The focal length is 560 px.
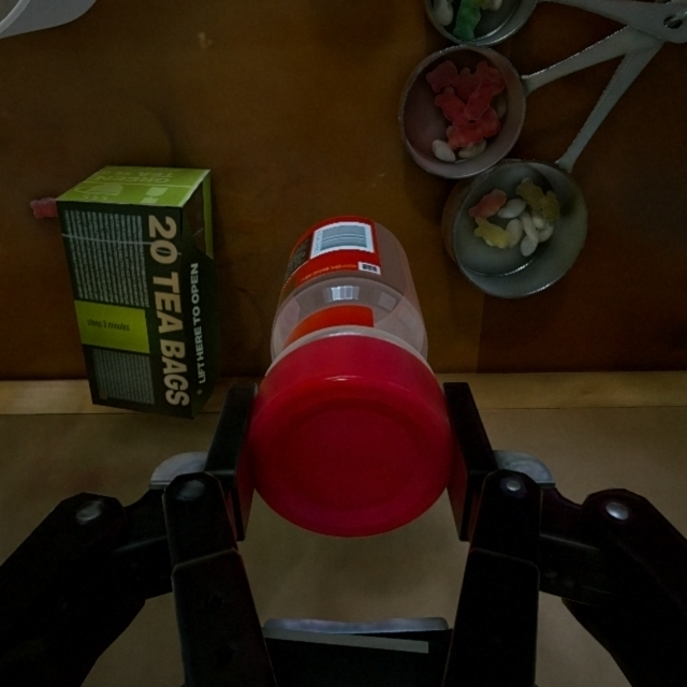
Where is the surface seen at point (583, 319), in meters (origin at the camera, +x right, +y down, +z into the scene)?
(0.181, -0.018, 0.424)

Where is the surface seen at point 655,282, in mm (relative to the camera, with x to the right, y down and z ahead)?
(226, -44, 409)

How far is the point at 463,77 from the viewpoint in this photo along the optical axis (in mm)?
335

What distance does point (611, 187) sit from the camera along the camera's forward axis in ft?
1.231

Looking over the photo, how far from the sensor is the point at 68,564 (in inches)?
3.84

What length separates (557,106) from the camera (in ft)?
1.151

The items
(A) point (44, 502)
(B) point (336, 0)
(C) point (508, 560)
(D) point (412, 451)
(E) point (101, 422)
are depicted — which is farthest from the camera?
(E) point (101, 422)

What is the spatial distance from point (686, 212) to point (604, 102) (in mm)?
118

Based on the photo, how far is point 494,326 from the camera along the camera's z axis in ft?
1.403

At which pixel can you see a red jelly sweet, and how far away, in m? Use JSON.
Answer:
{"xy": [454, 106], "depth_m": 0.341}

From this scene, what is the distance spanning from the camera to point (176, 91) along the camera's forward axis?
34.8 centimetres

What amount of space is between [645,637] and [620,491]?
2.8 centimetres

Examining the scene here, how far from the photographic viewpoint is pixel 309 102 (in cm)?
35.1

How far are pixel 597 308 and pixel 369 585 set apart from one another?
0.866 feet

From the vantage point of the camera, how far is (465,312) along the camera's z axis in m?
0.422

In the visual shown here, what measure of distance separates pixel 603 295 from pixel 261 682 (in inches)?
15.86

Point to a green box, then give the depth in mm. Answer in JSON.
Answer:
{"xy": [156, 274], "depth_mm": 312}

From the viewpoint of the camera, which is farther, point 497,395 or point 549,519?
point 497,395

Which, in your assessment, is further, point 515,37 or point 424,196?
point 424,196
